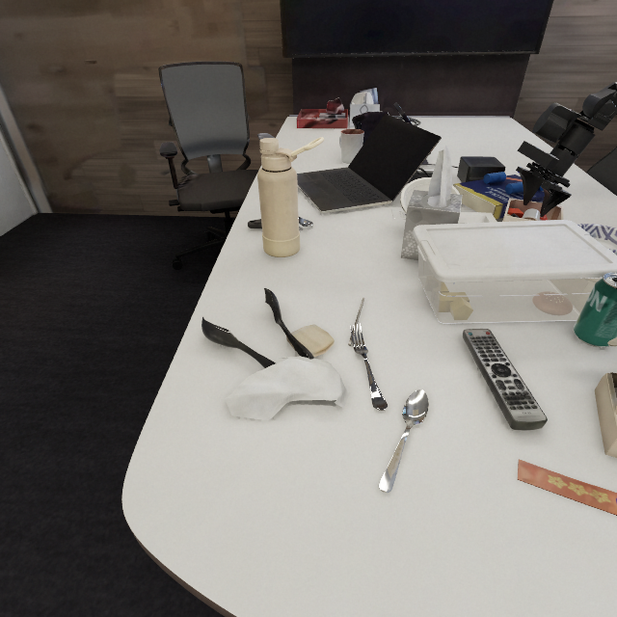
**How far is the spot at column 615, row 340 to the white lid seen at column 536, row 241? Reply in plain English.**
Around 286 mm, point to point.

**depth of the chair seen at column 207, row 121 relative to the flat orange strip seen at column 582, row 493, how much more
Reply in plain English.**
It's 1748 mm deeper.

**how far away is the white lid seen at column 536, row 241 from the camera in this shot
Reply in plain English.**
774 mm.

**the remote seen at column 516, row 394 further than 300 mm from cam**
Yes.

